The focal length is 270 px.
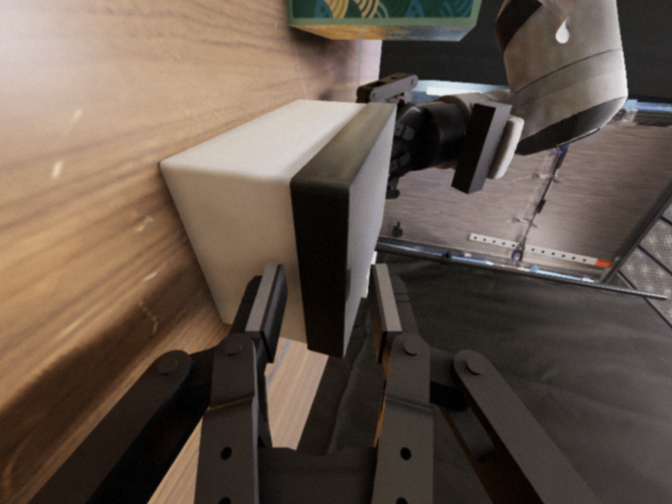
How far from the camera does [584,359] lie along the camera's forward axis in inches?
24.11

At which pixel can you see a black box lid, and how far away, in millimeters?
(342, 174), 104 millimeters

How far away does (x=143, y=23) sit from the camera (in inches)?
3.94

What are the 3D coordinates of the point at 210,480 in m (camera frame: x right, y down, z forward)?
(-0.027, 0.049, 0.058)

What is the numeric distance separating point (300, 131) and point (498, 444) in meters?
0.157

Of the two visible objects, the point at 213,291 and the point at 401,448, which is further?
the point at 213,291

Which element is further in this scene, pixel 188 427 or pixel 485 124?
pixel 485 124

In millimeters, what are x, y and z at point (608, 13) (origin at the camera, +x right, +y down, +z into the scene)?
(255, -224, 253)

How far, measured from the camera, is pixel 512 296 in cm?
77.7

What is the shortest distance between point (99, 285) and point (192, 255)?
46 mm

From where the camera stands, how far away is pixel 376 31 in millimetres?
212

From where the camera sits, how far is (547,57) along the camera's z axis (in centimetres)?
27.2

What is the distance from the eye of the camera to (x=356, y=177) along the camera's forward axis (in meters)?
0.103

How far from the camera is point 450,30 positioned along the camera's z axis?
0.193 m

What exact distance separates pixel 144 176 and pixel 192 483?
199 millimetres

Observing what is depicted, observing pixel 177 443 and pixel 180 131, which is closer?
pixel 177 443

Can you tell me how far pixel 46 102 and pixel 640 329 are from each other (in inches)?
42.86

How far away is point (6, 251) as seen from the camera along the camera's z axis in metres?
0.076
